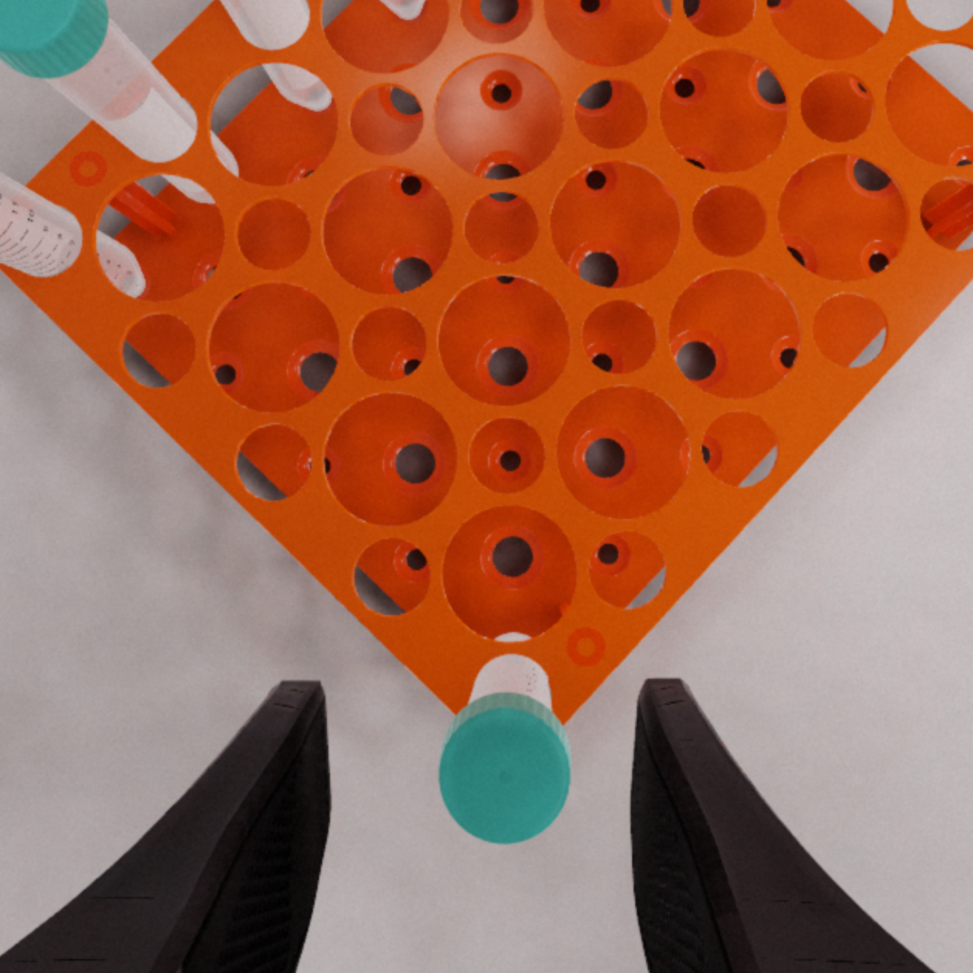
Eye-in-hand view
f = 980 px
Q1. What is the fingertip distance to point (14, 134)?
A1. It measures 24.0 cm.

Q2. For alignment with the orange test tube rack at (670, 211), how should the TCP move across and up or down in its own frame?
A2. Shift 4.6 cm to the right and 4.0 cm up.

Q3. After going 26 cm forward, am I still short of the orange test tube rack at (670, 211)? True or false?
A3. False.

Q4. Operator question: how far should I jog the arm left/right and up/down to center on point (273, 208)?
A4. Go 6.3 cm to the left and 4.0 cm up.

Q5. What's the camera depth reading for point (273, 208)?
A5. About 27.0 cm from the camera.

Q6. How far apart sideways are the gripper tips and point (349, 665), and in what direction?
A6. 4.2 cm to the left or so.

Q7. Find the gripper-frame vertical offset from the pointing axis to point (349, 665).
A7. In the end effector's frame, the vertical correction needed to align with point (349, 665) is 7.7 cm down.

